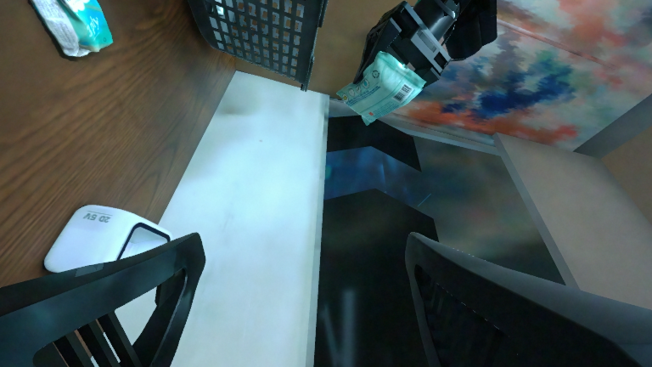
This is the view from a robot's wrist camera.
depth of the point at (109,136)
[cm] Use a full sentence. The point at (109,136) is at a depth of 35 centimeters.
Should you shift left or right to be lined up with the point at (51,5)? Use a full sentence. Relative to the gripper, the point at (51,5) is on the left.
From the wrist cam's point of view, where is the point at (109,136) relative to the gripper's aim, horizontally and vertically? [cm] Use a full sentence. You point straight at the point at (109,136) after moving 31 centimeters to the left and 0 centimeters up.
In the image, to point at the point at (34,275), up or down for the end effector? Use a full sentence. For the fingers to point right at the point at (34,275), the wrist-cam view says move down.
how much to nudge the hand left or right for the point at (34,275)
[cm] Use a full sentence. The off-center distance of the point at (34,275) from the gripper centerline is 33 centimeters to the left.
